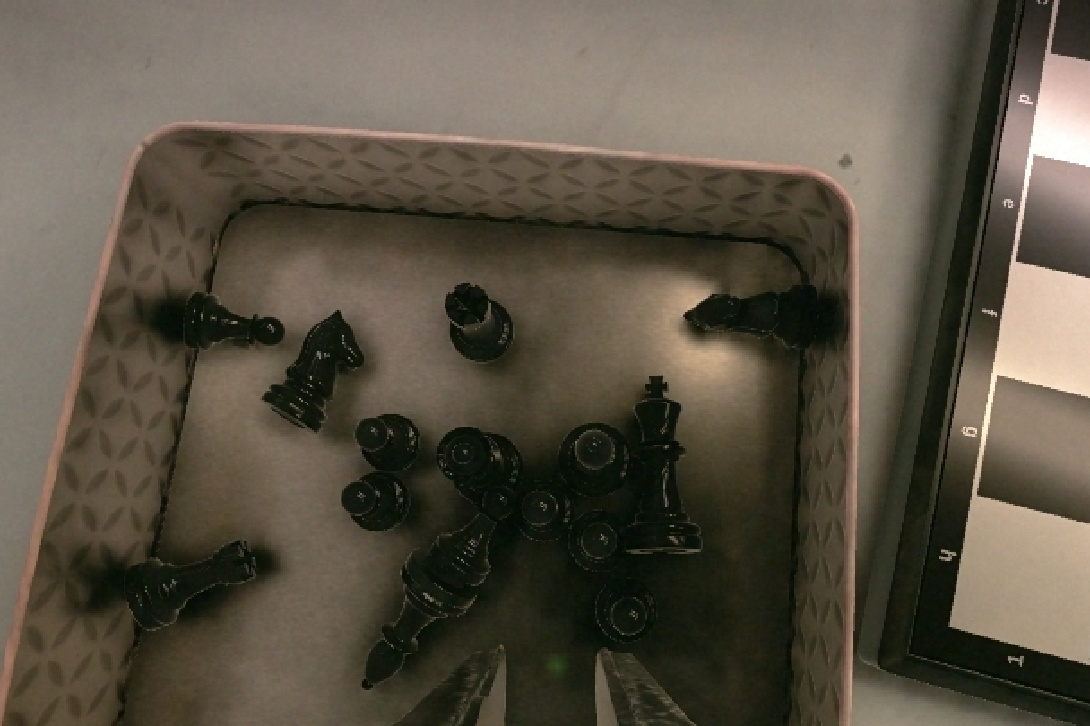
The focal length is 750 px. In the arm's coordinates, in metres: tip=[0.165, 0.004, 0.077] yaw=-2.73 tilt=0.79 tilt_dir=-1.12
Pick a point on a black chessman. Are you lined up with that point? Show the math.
Black chessman: at (766, 319)
Spot straight below the gripper: (569, 602)
Error right in the image ≈ 0.052 m
Error up in the image ≈ 0.072 m
Image right, in the arm's axes = (cos(yaw), sin(yaw)) = (cos(-2.73), sin(-2.73)) = (-0.916, -0.400)
Image up, in the arm's axes = (-sin(yaw), cos(yaw)) = (0.400, -0.916)
Move = error right × image right + error up × image up = 0.052 × (-0.916, -0.400) + 0.072 × (0.400, -0.916) = (-0.019, -0.087) m
Target = tip + move = (0.165, 0.004) + (-0.019, -0.087) = (0.146, -0.083) m
Distance to move = √((-0.019)² + (-0.087)²) = 0.089 m
Lined up (within 0.02 m)? 0.089 ≥ 0.02, so no
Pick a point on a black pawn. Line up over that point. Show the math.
Black pawn: at (386, 440)
Spot straight below the gripper: (569, 602)
Error right in the image ≈ -0.044 m
Error up in the image ≈ 0.041 m
Image right, in the arm's axes = (cos(yaw), sin(yaw)) = (cos(-2.73), sin(-2.73)) = (-0.916, -0.400)
Image up, in the arm's axes = (-sin(yaw), cos(yaw)) = (0.400, -0.916)
Move = error right × image right + error up × image up = -0.044 × (-0.916, -0.400) + 0.041 × (0.400, -0.916) = (0.057, -0.020) m
Target = tip + move = (0.165, 0.004) + (0.057, -0.020) = (0.222, -0.016) m
Distance to move = √(0.057² + (-0.020)²) = 0.060 m
Lined up before moving (within 0.02 m)? 0.060 ≥ 0.02, so no
